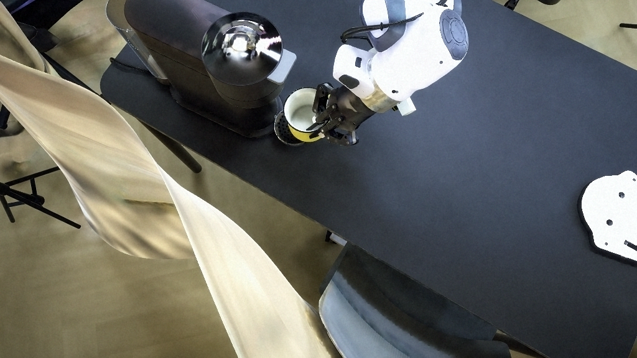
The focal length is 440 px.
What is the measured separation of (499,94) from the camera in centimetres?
103.4

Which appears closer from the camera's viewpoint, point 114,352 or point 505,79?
point 505,79

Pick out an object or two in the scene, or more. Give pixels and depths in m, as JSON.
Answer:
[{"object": "black coffee machine", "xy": [226, 54], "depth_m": 0.717}]

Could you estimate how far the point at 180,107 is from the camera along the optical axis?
3.371 feet

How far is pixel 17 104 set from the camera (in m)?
0.657

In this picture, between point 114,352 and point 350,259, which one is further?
point 114,352

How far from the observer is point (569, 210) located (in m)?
0.967

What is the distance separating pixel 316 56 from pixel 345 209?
14.80 inches

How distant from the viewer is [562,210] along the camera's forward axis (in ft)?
3.173

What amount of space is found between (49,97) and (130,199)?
51.8cm

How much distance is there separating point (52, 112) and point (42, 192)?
1.333 m

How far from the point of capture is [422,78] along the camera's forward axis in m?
0.648

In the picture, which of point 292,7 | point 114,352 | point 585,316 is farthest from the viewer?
point 114,352

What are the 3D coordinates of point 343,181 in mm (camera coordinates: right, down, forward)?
(55, 6, 984)

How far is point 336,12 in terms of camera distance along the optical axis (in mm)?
1088

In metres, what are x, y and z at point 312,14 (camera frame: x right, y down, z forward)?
(-0.014, -0.404, 1.087)

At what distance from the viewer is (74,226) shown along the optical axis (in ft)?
5.475

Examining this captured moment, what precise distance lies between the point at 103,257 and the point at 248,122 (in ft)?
3.477
